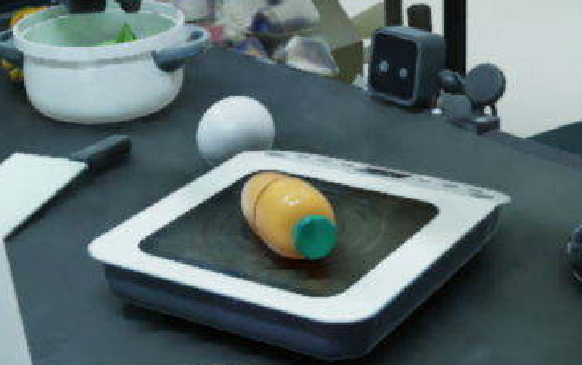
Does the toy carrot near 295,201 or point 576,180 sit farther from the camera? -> point 576,180
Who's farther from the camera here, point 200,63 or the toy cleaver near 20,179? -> point 200,63
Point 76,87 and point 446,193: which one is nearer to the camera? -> point 446,193
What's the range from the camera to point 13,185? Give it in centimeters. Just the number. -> 77.2
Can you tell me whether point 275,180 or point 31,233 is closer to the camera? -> point 275,180
